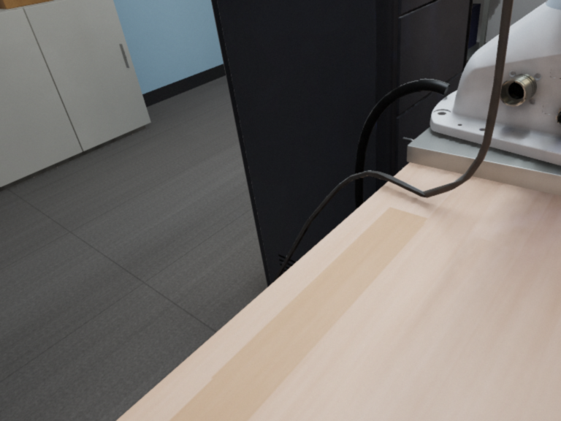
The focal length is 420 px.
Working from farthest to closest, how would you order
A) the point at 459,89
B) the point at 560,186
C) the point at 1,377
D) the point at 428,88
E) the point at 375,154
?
1. the point at 1,377
2. the point at 375,154
3. the point at 428,88
4. the point at 459,89
5. the point at 560,186

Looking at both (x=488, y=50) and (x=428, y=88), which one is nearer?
(x=488, y=50)

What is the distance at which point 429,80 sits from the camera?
1.533 feet

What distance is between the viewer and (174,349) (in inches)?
49.62

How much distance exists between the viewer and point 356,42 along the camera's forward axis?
2.200 feet

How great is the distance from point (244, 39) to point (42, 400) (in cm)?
109.5

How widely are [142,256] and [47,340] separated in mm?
440

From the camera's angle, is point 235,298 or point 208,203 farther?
point 208,203

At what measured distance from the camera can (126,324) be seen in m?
1.372

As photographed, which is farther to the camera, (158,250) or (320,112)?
(158,250)

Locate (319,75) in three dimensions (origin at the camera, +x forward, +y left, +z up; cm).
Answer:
(74.9, -6.9, 23.8)

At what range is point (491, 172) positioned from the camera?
0.369m

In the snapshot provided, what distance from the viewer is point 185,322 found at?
1.347 meters

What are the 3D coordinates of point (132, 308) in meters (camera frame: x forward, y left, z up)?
(1.431, 0.499, -0.332)

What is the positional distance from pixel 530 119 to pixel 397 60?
1.111 ft

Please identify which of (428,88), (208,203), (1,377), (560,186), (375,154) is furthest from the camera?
(208,203)

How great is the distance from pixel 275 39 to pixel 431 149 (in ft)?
1.573

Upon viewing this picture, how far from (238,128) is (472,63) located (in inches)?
25.71

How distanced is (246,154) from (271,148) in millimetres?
92

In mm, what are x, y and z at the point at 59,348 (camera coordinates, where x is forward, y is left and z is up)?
(1325, 690, -430)

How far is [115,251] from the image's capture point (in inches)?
67.95

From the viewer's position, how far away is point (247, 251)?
1.612 meters

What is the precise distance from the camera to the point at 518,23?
1.214 feet
